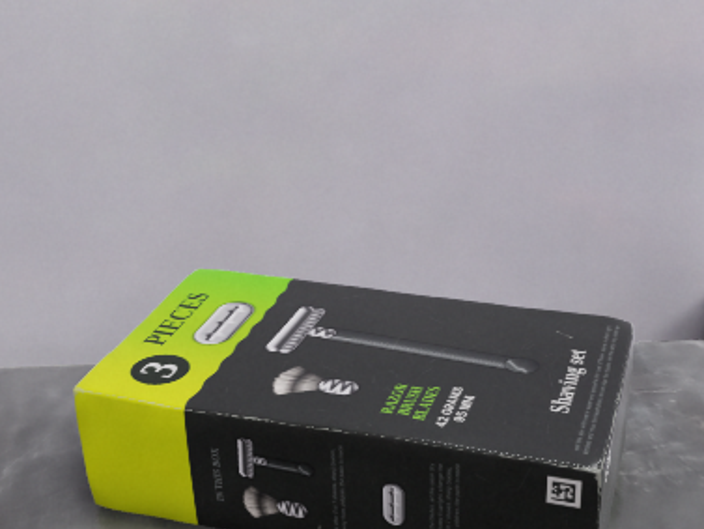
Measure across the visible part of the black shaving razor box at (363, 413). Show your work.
True size ≈ 18.3 cm
Opposite edges: (97, 363), (619, 463)
Size in pixels = √((619 − 97)² + (463 − 363)²) = 531 px
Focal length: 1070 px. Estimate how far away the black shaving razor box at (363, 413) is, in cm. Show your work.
Distance from the camera = focal length × true size / size in pixels = 1070 × 18.3 / 531 = 36.9 cm
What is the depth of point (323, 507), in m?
0.354
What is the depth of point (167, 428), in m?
0.360
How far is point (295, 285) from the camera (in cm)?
43.1
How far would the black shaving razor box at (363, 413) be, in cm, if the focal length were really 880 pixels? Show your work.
Distance from the camera = focal length × true size / size in pixels = 880 × 18.3 / 531 = 30.3 cm
